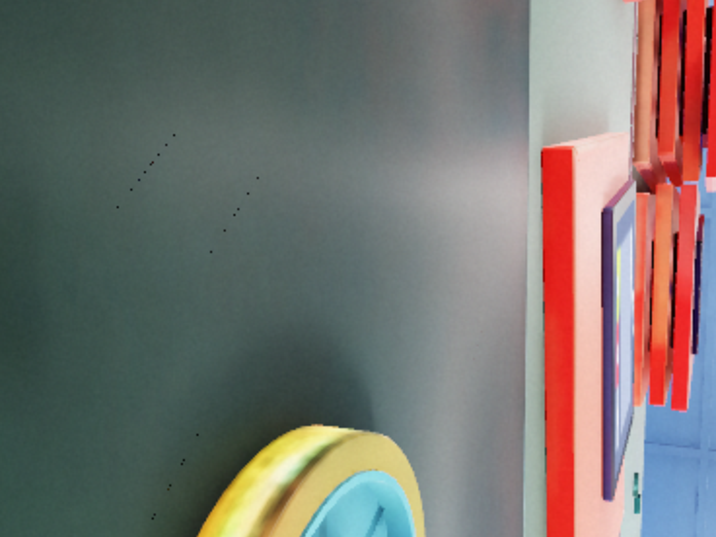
Is the red slab located at <695, 26> less than 50 in away from where the picture was taken?
A) Yes
B) No
Answer:
A
Is the tablet located at <617, 253> less than 30 in away from where the picture was taken?
A) Yes
B) No
Answer:
A
Is the spot at pixel <530, 281> less than 7 in away from where the picture was taken?
A) Yes
B) No
Answer:
B
Is the spot at pixel <713, 168> less than 60 in away from where the picture was taken?
A) No
B) Yes
Answer:
B
Is the spot at pixel <549, 137> less than 7 in away from where the picture was taken?
A) No
B) Yes
Answer:
A
Is the spot at pixel <84, 43> less than 10 in away from where the picture was taken?
A) No
B) Yes
Answer:
B
